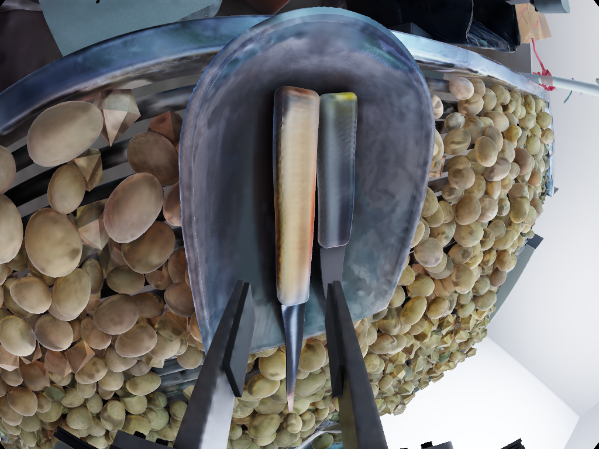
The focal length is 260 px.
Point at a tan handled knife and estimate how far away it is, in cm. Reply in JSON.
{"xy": [303, 136], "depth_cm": 16.3}
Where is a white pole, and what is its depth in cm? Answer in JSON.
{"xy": [536, 78], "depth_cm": 30.8}
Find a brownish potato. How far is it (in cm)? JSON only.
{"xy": [470, 206], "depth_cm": 28.2}
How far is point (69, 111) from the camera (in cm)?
9.5
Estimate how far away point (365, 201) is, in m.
0.219
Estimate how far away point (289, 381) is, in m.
0.224
